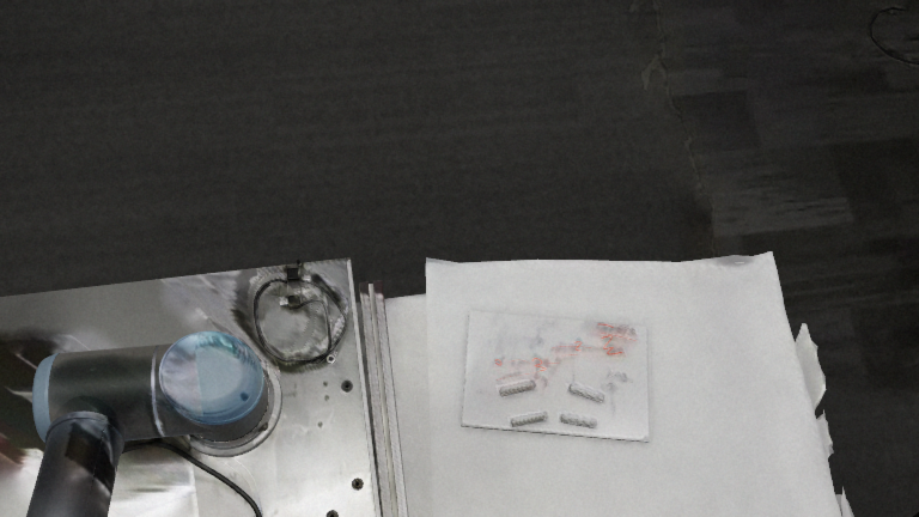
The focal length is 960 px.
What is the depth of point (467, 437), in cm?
152.4
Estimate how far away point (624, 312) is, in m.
1.624
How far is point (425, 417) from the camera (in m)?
1.532
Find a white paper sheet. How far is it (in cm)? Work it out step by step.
Position in the image: (720, 353)
Edges: (429, 390), (806, 384)
Size in the image = sqrt((806 - 429)^2 + (390 - 384)^2) = 377 px
True size: about 62.3 cm
Depth = focal length * true size / size in the image = 960 * 62.3 / 377 = 158.6 cm
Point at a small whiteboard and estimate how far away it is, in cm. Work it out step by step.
Position in the image: (515, 352)
Edges: (465, 368), (648, 384)
Size in the image = sqrt((648 - 465)^2 + (384 - 368)^2) = 184 px
True size: about 30.2 cm
Depth = focal length * true size / size in the image = 960 * 30.2 / 184 = 157.6 cm
